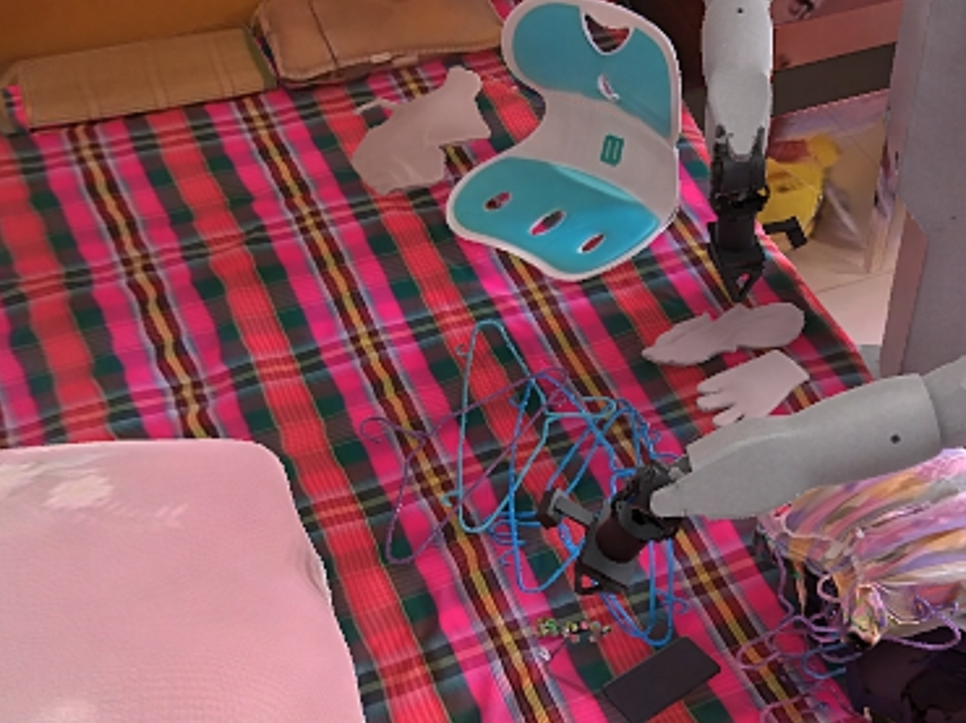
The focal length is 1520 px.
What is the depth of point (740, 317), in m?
2.393
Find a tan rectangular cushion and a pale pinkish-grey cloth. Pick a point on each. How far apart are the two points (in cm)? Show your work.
Tan rectangular cushion: pixel (77, 79), depth ≈ 269.7 cm
Pale pinkish-grey cloth: pixel (442, 118), depth ≈ 269.8 cm
Gap across the image ≈ 65.0 cm
Depth gap = 269.8 − 269.7 = 0.1 cm
Straight-line distance = √(gap across the image² + depth gap²) = √(65.0² + 0.1²) = 65.0 cm
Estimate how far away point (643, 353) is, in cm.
233.6
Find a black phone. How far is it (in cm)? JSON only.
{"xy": [654, 682], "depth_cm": 193.0}
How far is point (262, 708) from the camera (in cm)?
132.4
